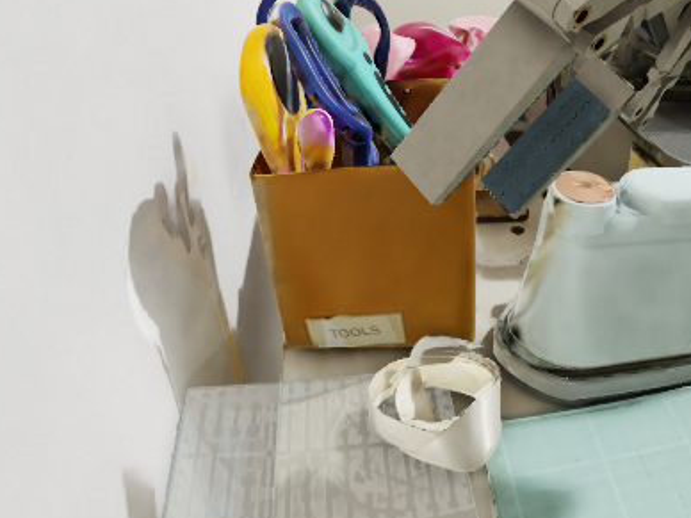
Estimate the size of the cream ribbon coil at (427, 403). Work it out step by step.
True size ~ 6.7 cm
Edges: (368, 403), (499, 403)
Size in pixels = 499 - 368 = 131 px
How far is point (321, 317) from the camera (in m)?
0.329
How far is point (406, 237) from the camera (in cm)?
29.4
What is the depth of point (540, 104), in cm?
57.0
